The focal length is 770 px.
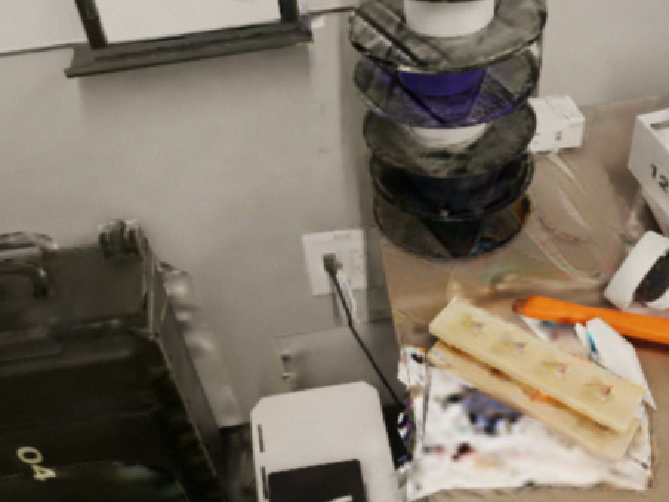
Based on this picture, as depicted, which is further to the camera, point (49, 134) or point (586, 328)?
point (49, 134)

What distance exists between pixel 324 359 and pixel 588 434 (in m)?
0.833

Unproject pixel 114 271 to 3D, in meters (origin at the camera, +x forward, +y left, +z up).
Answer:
(1.198, 0.337, -0.032)

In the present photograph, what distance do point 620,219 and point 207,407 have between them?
916 millimetres

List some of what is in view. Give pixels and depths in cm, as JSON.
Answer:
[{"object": "crumpled white sheet", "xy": [484, 443], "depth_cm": 74.8}, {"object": "filament spool", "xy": [449, 159], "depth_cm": 85.9}]

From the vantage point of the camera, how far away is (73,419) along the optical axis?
1160 millimetres

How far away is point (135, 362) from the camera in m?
1.096

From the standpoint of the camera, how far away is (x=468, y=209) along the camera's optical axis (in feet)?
2.920

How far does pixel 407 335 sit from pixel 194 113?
0.473m

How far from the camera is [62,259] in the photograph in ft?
4.033

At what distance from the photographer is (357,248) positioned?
1309 millimetres

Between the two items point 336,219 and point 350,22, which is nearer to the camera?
point 350,22

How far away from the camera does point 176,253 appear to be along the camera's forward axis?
129.1cm

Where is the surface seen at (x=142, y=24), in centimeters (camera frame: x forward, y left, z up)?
(97.7, 23.8, 28.1)

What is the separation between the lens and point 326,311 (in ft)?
4.663

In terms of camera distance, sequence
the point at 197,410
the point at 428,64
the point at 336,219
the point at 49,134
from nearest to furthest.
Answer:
1. the point at 428,64
2. the point at 49,134
3. the point at 336,219
4. the point at 197,410

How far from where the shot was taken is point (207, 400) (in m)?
1.559

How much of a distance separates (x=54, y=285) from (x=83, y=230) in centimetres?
10.9
